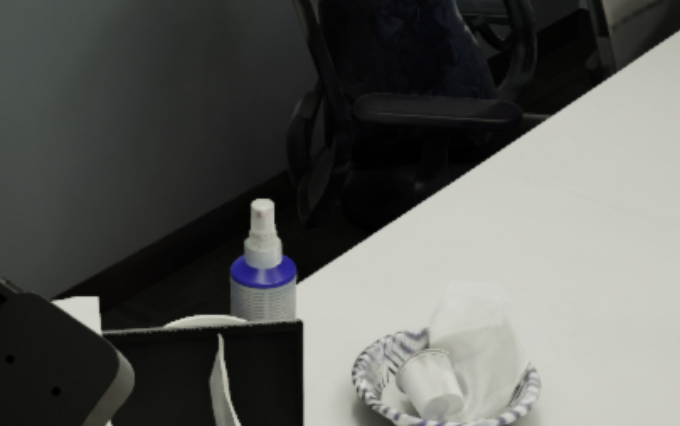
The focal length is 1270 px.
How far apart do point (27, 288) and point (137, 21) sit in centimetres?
54.0

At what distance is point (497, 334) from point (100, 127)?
1.461 meters

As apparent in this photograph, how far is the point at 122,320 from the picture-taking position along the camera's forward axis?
249.4 centimetres

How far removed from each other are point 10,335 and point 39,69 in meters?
1.841

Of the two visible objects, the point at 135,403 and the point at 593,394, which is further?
the point at 593,394

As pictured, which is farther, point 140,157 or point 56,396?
point 140,157

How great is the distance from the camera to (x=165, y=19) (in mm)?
2447

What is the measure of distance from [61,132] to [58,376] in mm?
1916

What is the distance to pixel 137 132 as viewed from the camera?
246.3 cm

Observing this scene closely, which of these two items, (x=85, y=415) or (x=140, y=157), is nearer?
(x=85, y=415)

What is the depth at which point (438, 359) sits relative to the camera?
3.344 feet

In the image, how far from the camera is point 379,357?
3.446 feet

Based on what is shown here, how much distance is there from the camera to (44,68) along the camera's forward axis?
221.0 cm

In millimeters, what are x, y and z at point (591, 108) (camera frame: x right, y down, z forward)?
(326, -135, 1661)

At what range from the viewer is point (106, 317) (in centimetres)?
250.4

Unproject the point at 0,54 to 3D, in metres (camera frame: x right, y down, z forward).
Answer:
(-0.569, -0.266, 2.118)

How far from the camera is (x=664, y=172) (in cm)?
148.1
